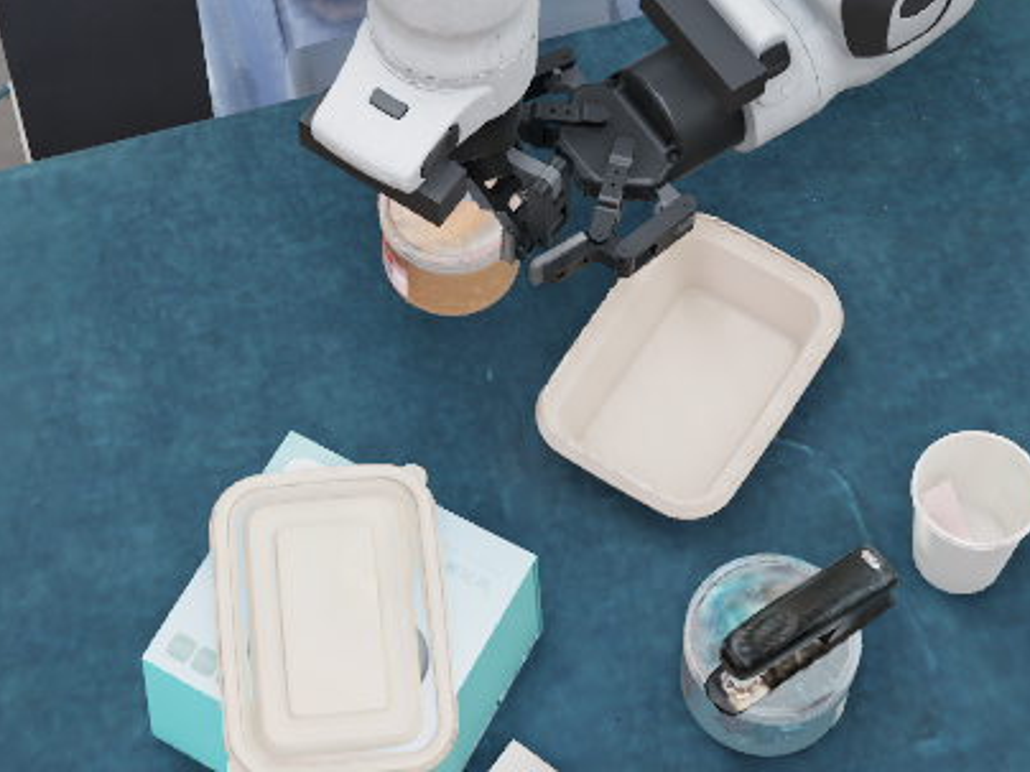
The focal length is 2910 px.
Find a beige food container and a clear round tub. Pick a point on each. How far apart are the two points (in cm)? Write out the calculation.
Beige food container: at (618, 408), depth ≈ 178.6 cm
Clear round tub: at (493, 281), depth ≈ 168.1 cm
Difference in the image plane ≈ 11.7 cm
Depth difference = 178.6 - 168.1 = 10.5 cm
Distance = √(difference in the image plane² + depth difference²) = √(11.7² + 10.5²) = 15.7 cm
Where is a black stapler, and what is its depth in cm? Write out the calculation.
Position in the image: (863, 589)
Edge pixels: (706, 693), (889, 565)
Span in pixels = √((889 - 706)² + (693 - 565)²) = 223 px
Physical span ≈ 12.3 cm
Depth = focal length · physical span / span in pixels = 2910 · 12.3 / 223 = 160.5 cm
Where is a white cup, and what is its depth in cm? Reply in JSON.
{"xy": [998, 498], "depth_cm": 170.6}
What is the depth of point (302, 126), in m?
1.528
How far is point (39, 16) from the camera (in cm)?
202.2
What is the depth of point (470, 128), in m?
1.505
